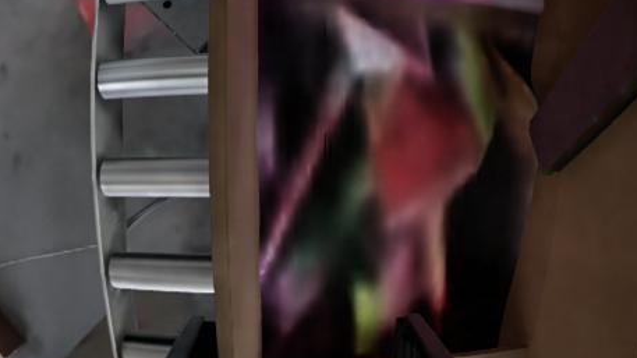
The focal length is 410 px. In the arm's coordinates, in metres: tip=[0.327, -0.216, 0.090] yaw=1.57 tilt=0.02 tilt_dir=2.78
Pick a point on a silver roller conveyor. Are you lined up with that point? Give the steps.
Silver roller conveyor: at (119, 177)
Going straight down, the gripper lands at: (300, 296)
Offset right in the image ≈ -0.113 m
Offset up in the image ≈ 0.028 m
Image right, in the arm's axes = (cos(yaw), sin(yaw)) = (cos(1.57), sin(1.57)) = (0.001, 1.000)
Image up, in the arm's axes = (-sin(yaw), cos(yaw)) = (-1.000, 0.001)
Move = offset right × image right + offset up × image up = -0.113 × (0.001, 1.000) + 0.028 × (-1.000, 0.001) = (-0.028, -0.113) m
Goal = tip + move = (0.327, -0.216) + (-0.028, -0.113) = (0.299, -0.329) m
Length of the move = √((-0.028)² + (-0.113)²) = 0.116 m
Lined up (within 0.02 m)? 0.116 ≥ 0.02, so no
